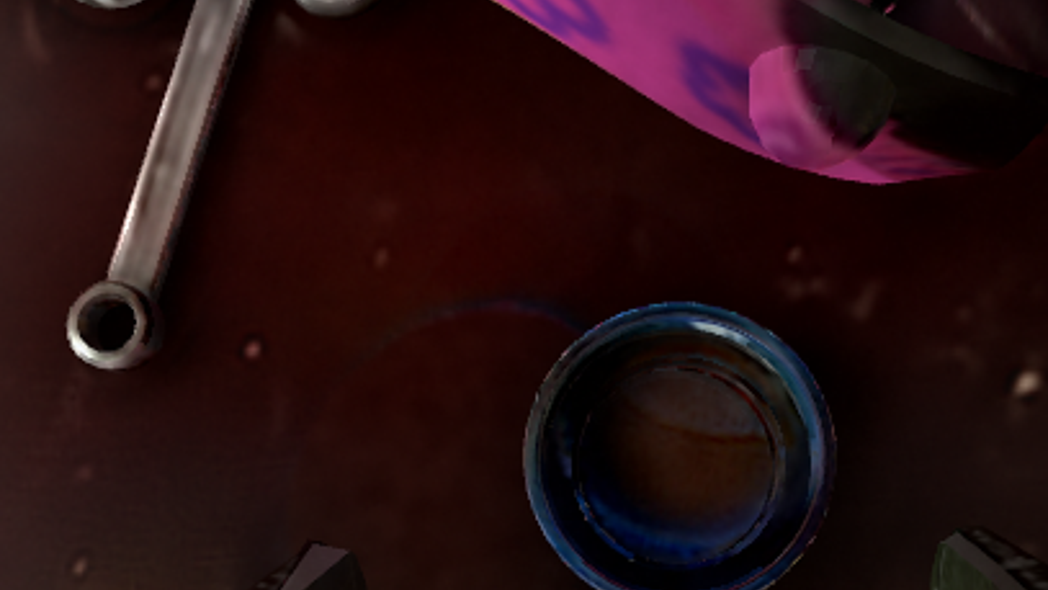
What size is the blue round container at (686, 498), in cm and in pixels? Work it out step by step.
Actual size: about 4.2 cm
Edges: (570, 348), (790, 567)
Size in pixels = sqrt((790 - 570)^2 + (567 - 348)^2) = 310 px
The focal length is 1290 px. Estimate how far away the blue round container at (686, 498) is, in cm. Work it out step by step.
Depth = focal length * actual size / size in pixels = 1290 * 4.2 / 310 = 17.5 cm
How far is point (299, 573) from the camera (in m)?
0.130
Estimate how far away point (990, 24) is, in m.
0.147
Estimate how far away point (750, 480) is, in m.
0.187
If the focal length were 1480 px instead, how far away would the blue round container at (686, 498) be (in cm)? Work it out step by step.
Depth = focal length * actual size / size in pixels = 1480 * 4.2 / 310 = 20.1 cm
